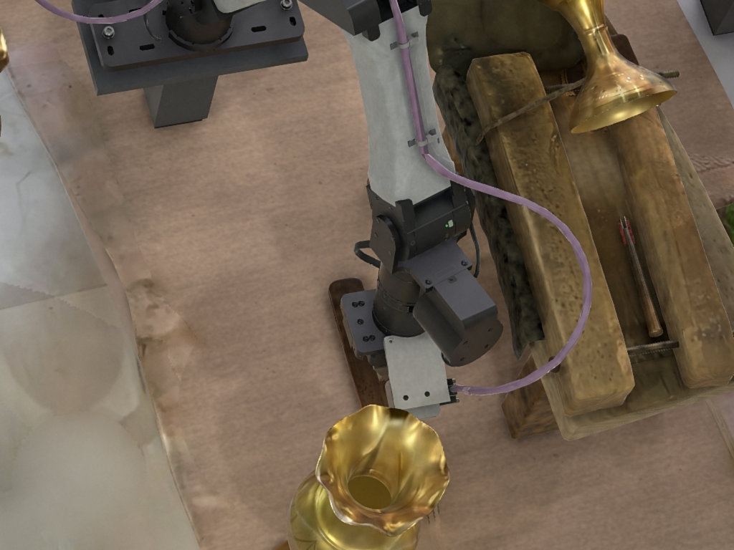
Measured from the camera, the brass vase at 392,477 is 2.35 meters away.
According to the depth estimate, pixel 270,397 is 2.66 meters from the camera.
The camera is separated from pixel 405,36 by 2.23 meters.
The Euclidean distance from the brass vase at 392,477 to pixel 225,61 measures 0.50 meters.
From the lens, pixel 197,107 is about 2.74 meters away.
